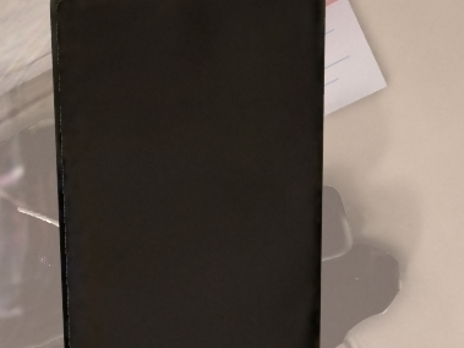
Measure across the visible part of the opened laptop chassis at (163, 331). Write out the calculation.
Real size ≈ 3.8 cm
Edge pixels: (63, 335), (320, 327)
Size in the image = √((320 − 63)² + (335 − 327)²) = 257 px
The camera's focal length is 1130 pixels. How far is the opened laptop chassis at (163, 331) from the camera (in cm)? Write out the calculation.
Distance = focal length × real size / size in the image = 1130 × 3.8 / 257 = 16.7 cm
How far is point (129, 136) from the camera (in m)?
0.165
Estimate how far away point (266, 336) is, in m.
0.169
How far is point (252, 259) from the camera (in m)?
0.167
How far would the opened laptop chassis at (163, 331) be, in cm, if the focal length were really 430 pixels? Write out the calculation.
Distance = focal length × real size / size in the image = 430 × 3.8 / 257 = 6.4 cm
